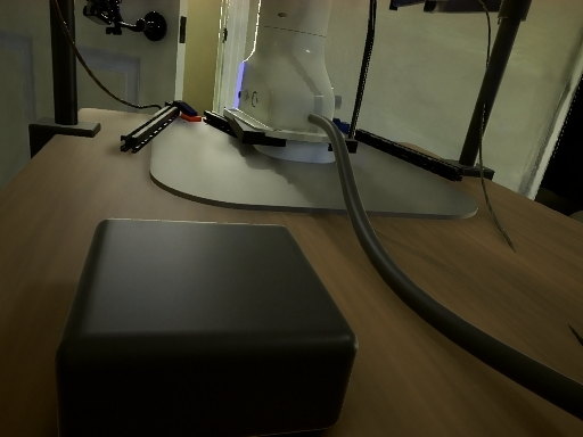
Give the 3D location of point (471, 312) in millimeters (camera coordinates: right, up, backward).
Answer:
(130, -68, -315)

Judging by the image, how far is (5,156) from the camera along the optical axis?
133.3cm

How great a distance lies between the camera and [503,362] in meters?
0.238

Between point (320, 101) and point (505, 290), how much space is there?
37.1 cm

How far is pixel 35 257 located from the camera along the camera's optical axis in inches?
11.47

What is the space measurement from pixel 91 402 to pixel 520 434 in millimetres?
195

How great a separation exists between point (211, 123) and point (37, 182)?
391mm

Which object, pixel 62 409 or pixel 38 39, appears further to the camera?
pixel 38 39

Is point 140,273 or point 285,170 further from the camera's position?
point 285,170

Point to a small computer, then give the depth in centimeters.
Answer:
(263, 338), 16.7 centimeters

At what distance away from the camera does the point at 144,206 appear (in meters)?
0.402

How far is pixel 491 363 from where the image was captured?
9.62 inches

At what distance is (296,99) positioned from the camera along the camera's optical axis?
1.994 ft

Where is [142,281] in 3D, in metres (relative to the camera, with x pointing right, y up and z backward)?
(-0.064, -0.027, -0.189)

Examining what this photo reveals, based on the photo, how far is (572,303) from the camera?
1.163 feet

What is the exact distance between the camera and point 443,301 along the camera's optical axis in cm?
32.4

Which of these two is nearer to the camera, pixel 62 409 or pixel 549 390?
pixel 62 409

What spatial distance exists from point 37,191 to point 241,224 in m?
0.240
